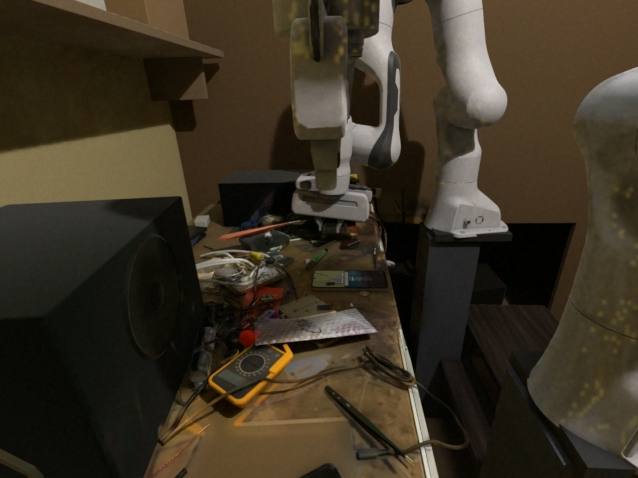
Prompt: Is the coiled cable at [389, 366] nearer the camera than pixel [166, 460], or is it the reverse?
Response: pixel [166, 460]

Prompt: Out of the bubble wrap bag at [270, 331] and the black tweezers at [381, 435], which one is the farther away?
Response: the bubble wrap bag

Prompt: Which is farther away in this picture, pixel [235, 87] or the smartphone at [360, 278]?
Response: pixel [235, 87]

Prompt: Camera-to-pixel [579, 21] range? Roughly is fine.
Response: around 99 centimetres

Prompt: Please report the distance between the lens and pixel [453, 270]. Roughly is fine.
Response: around 96 centimetres

